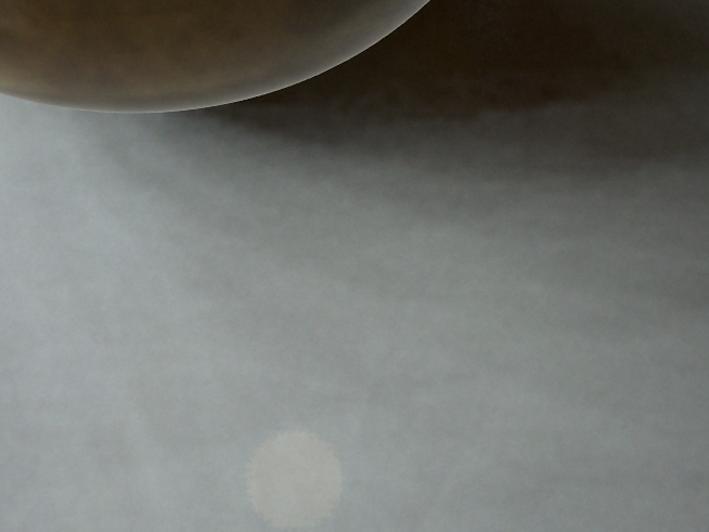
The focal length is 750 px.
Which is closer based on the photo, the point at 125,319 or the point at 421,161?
the point at 125,319

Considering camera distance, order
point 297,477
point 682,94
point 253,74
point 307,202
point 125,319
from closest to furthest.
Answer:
point 253,74
point 297,477
point 125,319
point 307,202
point 682,94

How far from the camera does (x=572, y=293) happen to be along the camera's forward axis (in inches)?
10.41

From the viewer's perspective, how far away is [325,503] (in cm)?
23.3

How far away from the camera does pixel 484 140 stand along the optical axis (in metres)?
0.29

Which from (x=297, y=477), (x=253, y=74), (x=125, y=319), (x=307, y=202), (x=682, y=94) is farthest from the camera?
(x=682, y=94)

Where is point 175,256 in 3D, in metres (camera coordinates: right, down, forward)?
(-0.064, -0.003, 0.267)

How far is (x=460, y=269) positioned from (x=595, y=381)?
59mm

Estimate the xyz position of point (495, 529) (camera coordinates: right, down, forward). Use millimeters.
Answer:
(43, 80, 231)

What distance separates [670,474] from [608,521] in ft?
0.09

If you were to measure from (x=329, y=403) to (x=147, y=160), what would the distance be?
0.12 m

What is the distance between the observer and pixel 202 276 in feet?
0.87

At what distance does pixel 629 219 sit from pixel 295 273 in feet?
0.41

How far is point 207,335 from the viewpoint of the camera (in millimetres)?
255

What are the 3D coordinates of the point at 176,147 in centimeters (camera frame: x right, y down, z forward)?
(-6.8, -4.5, 28.7)

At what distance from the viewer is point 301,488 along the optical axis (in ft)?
0.77

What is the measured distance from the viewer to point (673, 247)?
0.27 metres

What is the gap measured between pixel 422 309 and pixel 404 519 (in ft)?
0.23

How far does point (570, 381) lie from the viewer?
0.25m

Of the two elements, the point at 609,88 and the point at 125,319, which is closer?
the point at 125,319

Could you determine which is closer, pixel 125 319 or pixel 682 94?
pixel 125 319

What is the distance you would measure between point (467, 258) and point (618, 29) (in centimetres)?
12.7

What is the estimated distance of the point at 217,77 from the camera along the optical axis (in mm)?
211
